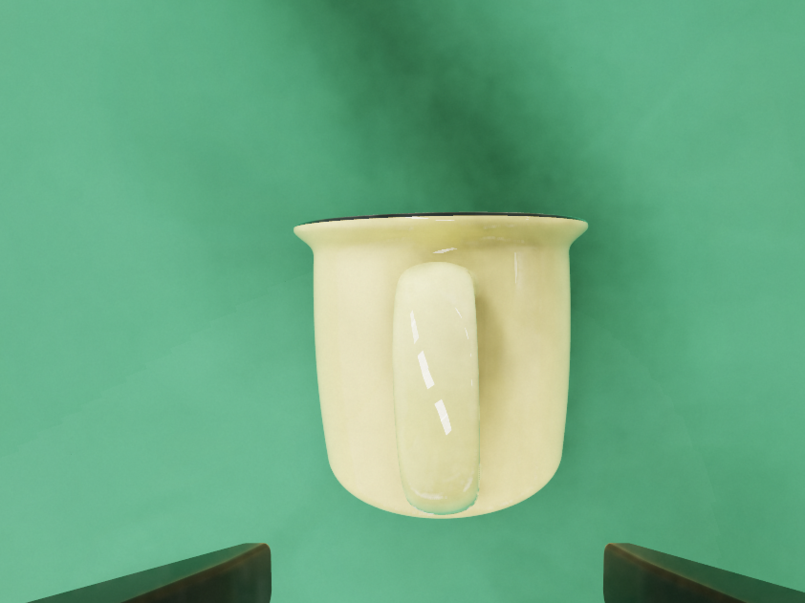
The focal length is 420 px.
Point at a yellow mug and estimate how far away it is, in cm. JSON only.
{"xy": [440, 294], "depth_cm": 7.9}
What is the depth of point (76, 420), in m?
0.203
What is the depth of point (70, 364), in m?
0.201
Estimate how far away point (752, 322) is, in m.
0.195
